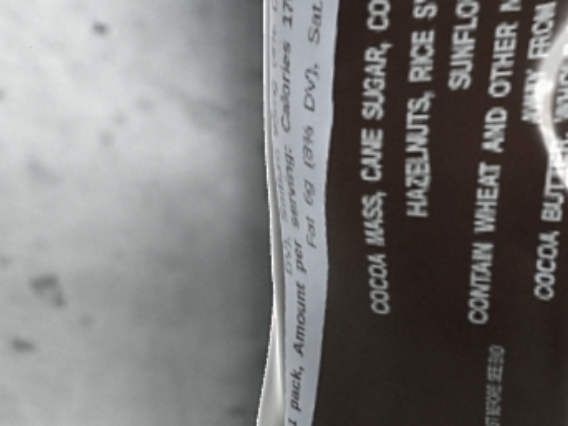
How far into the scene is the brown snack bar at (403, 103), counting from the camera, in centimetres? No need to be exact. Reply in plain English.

10 centimeters or so.

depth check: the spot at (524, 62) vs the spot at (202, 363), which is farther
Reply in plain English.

It would be the spot at (202, 363).

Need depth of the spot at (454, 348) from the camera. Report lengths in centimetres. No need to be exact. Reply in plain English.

Somewhere near 11 centimeters.

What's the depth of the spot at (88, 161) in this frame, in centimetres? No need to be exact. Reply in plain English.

Roughly 13 centimeters from the viewpoint.

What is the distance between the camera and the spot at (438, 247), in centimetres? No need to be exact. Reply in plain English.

Somewhere near 11 centimeters.

